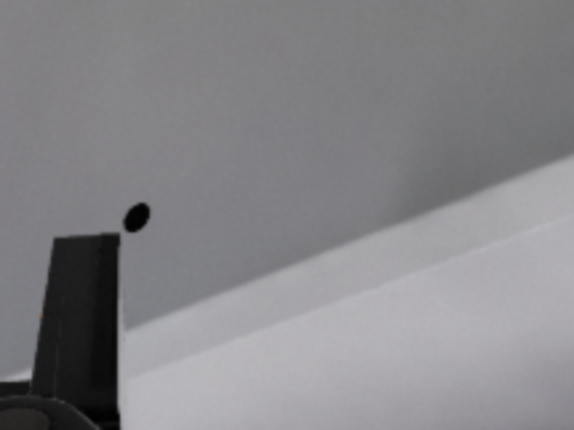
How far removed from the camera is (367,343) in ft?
0.787

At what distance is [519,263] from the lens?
22.4 cm

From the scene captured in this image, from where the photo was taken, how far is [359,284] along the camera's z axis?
0.225m

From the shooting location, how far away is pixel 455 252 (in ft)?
0.721

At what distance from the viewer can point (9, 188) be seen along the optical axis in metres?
0.266

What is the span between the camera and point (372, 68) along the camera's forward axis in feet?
0.760

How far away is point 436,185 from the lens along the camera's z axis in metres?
0.214

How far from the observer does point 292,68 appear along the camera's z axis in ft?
0.792
